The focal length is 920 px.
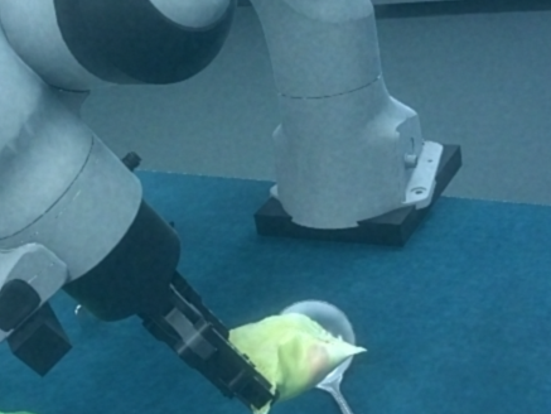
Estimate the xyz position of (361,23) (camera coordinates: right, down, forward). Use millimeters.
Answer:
(83, -179, 911)

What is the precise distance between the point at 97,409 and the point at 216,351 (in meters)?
0.276

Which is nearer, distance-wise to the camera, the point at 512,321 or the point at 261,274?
the point at 512,321

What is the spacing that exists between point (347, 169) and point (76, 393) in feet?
1.161

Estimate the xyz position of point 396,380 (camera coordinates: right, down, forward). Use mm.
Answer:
(98, 141, 760)

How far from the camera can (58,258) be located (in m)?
0.513

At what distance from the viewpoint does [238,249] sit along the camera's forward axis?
101.7 centimetres

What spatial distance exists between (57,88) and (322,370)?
0.855 feet

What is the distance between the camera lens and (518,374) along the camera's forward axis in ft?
2.440

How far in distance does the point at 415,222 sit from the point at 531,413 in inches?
12.53

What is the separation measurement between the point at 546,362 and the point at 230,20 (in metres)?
0.421

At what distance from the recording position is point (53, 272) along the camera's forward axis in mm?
514

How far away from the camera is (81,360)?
0.863m

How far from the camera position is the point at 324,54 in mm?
907

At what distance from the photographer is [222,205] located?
1.132 metres

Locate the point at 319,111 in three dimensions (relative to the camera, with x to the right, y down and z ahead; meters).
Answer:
(0.044, -0.096, 0.934)

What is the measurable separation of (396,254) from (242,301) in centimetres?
16.5

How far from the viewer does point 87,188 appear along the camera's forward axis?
506mm

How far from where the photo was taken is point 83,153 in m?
0.508
